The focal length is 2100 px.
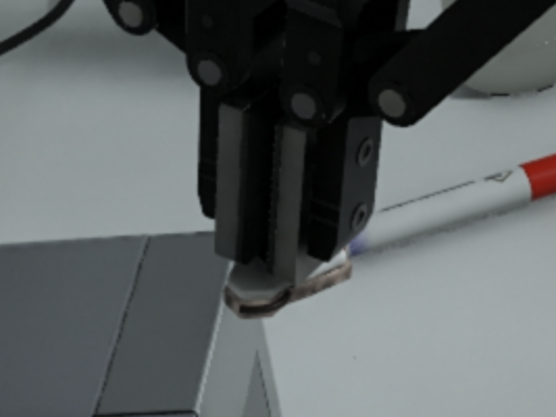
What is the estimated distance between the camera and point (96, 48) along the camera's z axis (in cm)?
119.3

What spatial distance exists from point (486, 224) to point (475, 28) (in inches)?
24.56

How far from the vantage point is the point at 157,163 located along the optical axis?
1.07 m

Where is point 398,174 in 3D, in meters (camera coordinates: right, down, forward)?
(0.059, -0.017, 1.028)

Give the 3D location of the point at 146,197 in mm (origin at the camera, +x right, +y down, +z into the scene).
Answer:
(-65, -6, 1047)

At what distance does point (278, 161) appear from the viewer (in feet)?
1.31

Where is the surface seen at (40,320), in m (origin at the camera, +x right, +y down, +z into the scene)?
(-0.057, 0.027, 0.503)

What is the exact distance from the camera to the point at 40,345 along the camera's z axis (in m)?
0.49

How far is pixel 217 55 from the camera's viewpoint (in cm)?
39.2

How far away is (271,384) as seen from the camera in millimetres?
550

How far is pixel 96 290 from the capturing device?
0.51 metres

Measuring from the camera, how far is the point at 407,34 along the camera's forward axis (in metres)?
0.39

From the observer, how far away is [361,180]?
0.41 meters
